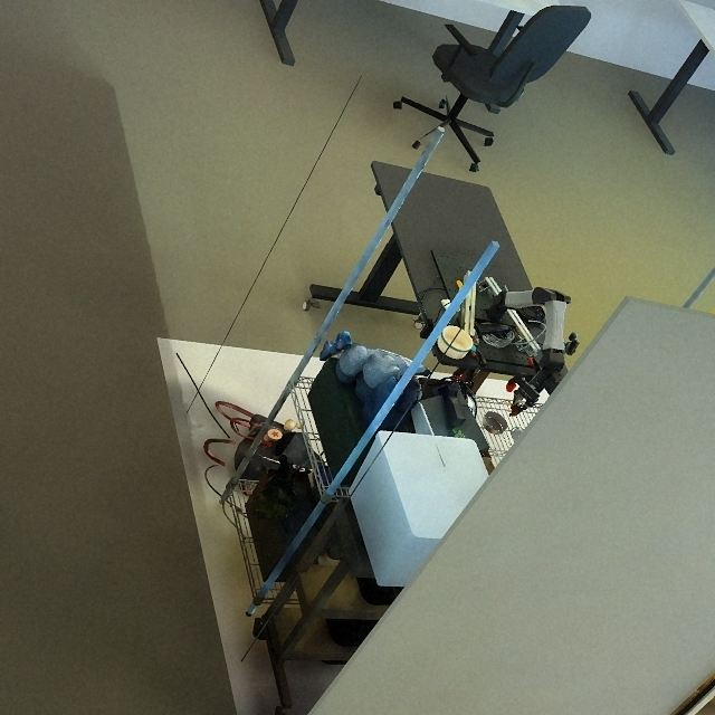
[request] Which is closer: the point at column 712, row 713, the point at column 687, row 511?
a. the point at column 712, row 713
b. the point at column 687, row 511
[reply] b. the point at column 687, row 511
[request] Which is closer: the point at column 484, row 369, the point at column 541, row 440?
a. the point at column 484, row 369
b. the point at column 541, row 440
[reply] b. the point at column 541, row 440
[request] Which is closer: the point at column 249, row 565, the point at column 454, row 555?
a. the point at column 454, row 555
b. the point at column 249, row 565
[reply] a. the point at column 454, row 555
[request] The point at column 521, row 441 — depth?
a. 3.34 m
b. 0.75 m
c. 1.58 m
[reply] a. 3.34 m
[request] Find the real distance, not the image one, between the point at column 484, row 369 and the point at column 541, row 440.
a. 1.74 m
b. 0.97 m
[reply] a. 1.74 m
